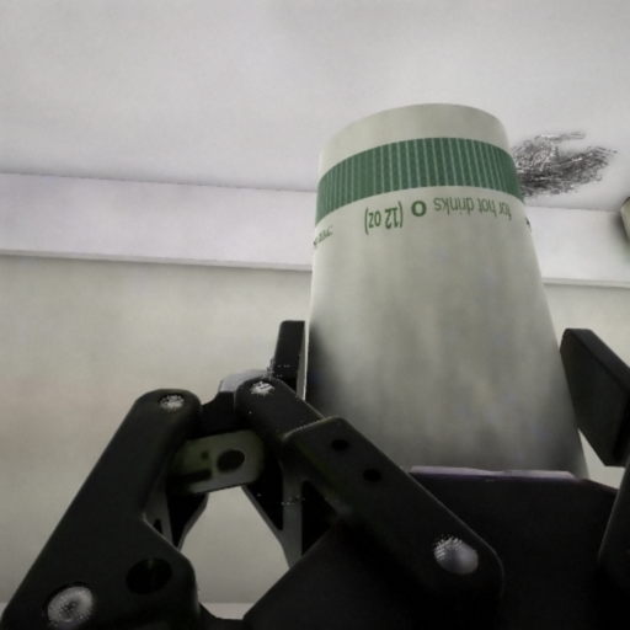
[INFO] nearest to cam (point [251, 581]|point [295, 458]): point [295, 458]
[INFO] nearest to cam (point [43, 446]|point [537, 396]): point [537, 396]
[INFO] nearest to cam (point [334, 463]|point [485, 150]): point [334, 463]
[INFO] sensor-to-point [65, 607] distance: 7 cm
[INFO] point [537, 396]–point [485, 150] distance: 7 cm
